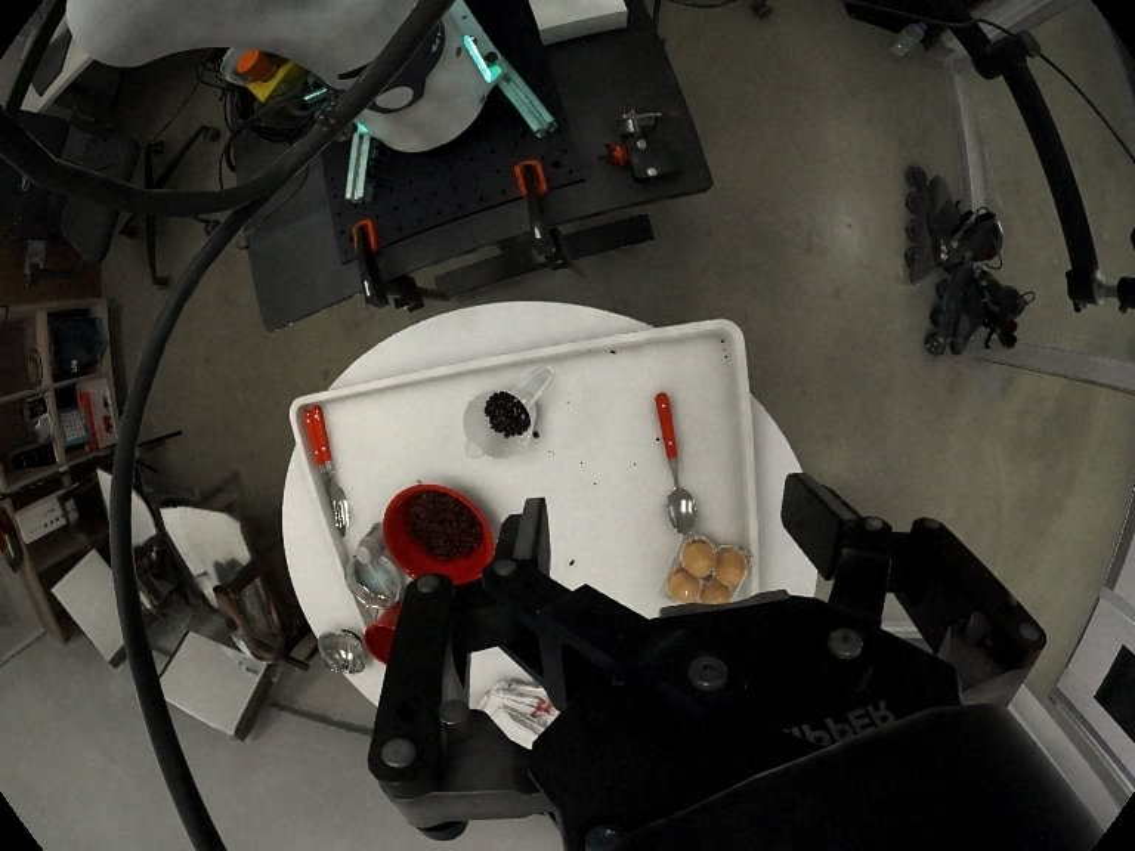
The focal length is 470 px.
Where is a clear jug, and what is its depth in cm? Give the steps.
Pixel: (495, 446)
Edge pixels: (499, 387), (525, 447)
Size in pixels = √((525 − 499)² + (447 − 387)²) = 65 px
True size ≈ 7.9 cm
Distance from the camera = focal length × true size / size in pixels = 470 × 7.9 / 65 = 57.1 cm
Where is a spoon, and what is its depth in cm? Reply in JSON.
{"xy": [684, 503], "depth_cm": 61.2}
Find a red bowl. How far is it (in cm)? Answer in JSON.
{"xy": [401, 547], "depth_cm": 63.0}
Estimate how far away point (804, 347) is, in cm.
123.4
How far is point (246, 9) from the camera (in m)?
0.149
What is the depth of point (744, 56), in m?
1.036
